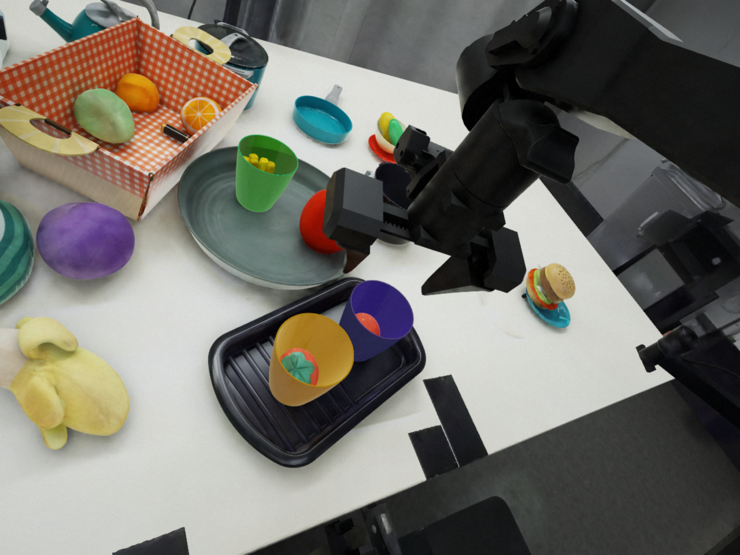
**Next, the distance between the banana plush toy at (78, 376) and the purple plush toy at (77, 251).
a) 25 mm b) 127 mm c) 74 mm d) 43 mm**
b

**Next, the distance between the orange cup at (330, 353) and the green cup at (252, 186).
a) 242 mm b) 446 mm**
a

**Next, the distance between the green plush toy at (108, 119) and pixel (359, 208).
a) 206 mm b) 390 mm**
b

